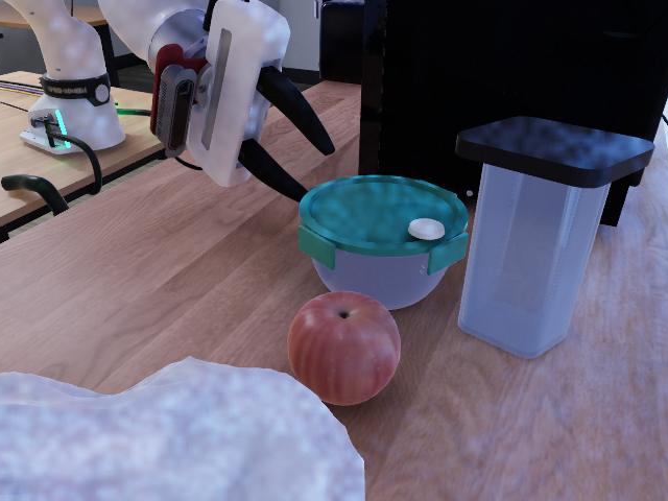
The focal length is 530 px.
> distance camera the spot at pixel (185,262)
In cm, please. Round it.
52
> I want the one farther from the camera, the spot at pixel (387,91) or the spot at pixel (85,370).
spot at pixel (387,91)
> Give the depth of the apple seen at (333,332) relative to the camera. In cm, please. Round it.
33
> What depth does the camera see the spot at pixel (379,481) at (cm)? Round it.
32
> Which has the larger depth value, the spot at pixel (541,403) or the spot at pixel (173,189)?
spot at pixel (173,189)
